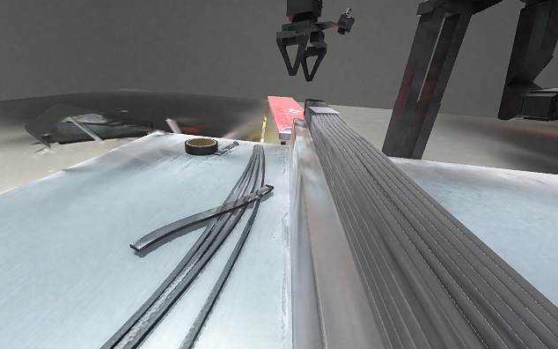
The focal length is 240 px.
Query: What's the camera's distance to point <502, 110> (meters)?
Result: 0.93 m
Query: Measure how far point <289, 128> and point <502, 110> are from each other. Measure in meters.
Result: 0.75 m
Query: what's the real distance point <334, 275> to point <531, 341>
Measure in meters.
Result: 0.09 m
Query: Can you tell how far point <289, 128> is from the camera (meters)?
Result: 0.95 m
Query: Estimate the camera's range to point <531, 341>. Measure in meters.
Result: 0.10 m
Query: camera to point <341, 287> distance pls
Measure in meters.
Result: 0.15 m
Query: What is the depth value of point <516, 317> (meters)?
Result: 0.11 m
Query: Where along the depth axis is point <334, 275>, counting from the camera (meters)?
Result: 0.16 m
